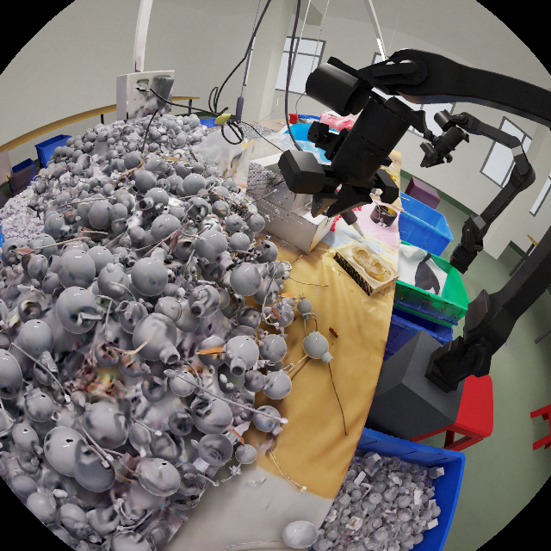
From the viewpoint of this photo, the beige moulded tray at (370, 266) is 0.466 m away.
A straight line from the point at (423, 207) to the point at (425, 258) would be 0.652 m long.
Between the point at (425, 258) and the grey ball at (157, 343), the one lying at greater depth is the point at (425, 258).
